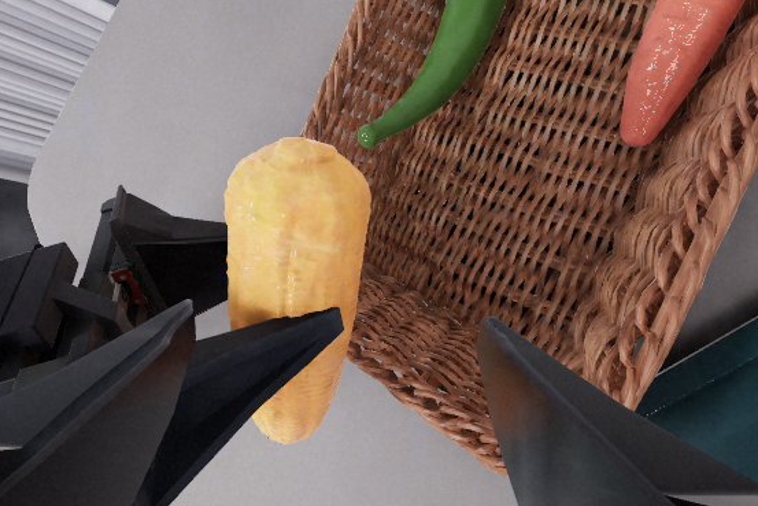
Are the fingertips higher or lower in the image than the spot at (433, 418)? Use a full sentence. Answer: The fingertips are higher in the image.
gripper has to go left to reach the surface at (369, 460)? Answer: no
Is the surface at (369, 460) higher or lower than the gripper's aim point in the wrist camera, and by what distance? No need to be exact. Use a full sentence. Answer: In the gripper frame, the vertical correction needed to align with the surface at (369, 460) is 7 inches down.
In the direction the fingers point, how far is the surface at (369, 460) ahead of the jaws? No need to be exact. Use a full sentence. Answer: In the pointing direction, the distance still to close between the jaws and the surface at (369, 460) is 5 inches.
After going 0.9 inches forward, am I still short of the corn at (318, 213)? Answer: yes
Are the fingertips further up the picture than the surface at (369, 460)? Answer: Yes.
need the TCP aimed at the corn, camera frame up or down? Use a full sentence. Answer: In the wrist camera frame, the gripper points at the corn by going up.
